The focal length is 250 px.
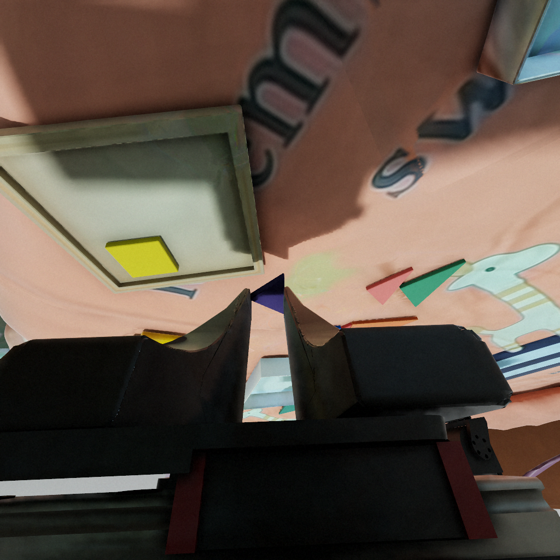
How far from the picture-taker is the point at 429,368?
31 mm

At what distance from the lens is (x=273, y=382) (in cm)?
45.0

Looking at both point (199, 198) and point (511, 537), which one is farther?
point (199, 198)

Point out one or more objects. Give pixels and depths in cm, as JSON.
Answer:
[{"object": "green triangle tile", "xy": [415, 289], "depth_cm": 25.1}, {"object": "small wooden tray", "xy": [138, 174], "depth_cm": 11.2}, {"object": "purple triangle tile", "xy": [264, 296], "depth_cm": 14.6}, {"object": "yellow square tile", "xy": [130, 252], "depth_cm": 14.5}, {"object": "pink triangle tile", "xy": [385, 285], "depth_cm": 23.8}]

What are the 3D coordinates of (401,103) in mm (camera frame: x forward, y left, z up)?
(105, -51, 74)

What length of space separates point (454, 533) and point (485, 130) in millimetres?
158

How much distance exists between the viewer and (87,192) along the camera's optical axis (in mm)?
116

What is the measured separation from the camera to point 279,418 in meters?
0.674

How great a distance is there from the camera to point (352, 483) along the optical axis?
0.086 ft

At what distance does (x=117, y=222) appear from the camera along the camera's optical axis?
13.2 cm

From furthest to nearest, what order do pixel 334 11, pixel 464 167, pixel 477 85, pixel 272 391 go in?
pixel 272 391, pixel 464 167, pixel 477 85, pixel 334 11

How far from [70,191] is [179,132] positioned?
62mm

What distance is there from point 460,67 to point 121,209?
0.160 meters

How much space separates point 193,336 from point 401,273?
0.203m

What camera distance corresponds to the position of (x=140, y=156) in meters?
0.106

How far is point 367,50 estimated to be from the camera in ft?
0.290

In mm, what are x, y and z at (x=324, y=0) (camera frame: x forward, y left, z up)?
(77, -14, 86)

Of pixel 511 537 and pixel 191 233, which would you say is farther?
pixel 191 233
